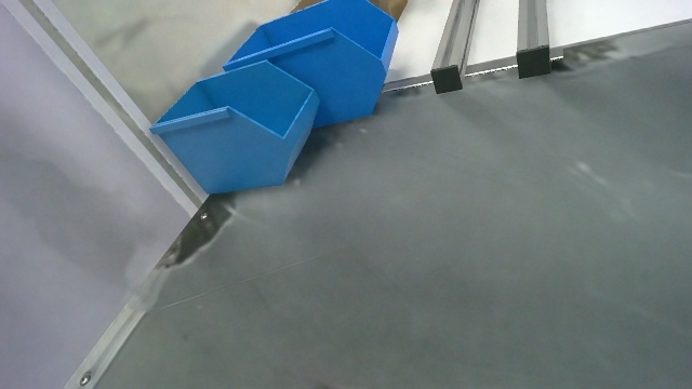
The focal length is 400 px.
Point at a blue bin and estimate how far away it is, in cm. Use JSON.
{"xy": [209, 130], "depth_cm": 41.5}
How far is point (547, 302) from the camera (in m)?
0.239
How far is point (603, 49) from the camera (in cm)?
40.4
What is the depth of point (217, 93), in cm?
49.9
